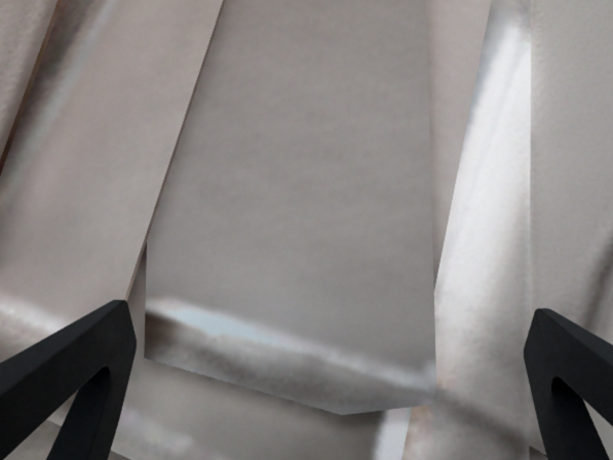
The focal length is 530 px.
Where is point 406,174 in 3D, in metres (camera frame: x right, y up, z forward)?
(0.031, 0.017, 0.163)

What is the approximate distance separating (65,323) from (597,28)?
0.20 metres

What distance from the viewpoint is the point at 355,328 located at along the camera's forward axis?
0.481 ft

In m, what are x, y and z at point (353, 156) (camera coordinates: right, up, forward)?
(0.015, 0.023, 0.165)

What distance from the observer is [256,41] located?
0.18 m

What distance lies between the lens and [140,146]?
16.6 cm

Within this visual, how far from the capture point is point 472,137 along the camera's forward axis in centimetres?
17.5

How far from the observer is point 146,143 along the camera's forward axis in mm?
167

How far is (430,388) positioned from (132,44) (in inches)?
5.72

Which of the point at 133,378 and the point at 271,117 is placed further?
the point at 271,117

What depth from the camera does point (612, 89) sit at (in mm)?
181

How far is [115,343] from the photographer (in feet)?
0.36

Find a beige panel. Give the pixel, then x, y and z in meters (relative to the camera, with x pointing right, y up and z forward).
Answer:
(257,250), at (-0.014, -0.006, 0.156)

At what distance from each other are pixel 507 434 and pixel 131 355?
10.1 centimetres

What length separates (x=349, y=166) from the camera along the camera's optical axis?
0.16m

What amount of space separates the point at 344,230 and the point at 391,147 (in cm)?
3.2

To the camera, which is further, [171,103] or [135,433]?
[171,103]
